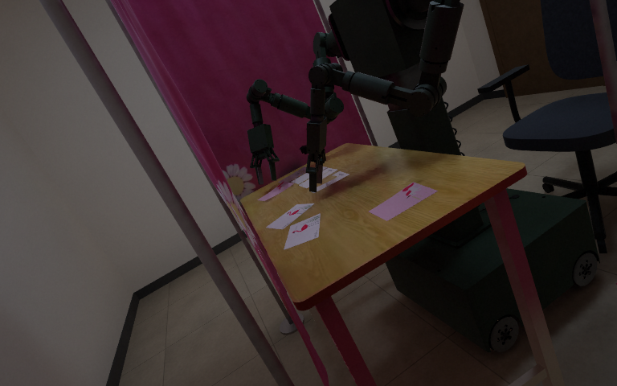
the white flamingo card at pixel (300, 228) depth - 963 mm.
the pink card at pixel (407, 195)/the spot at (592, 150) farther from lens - The spot at (592, 150).
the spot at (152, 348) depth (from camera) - 2278 mm.
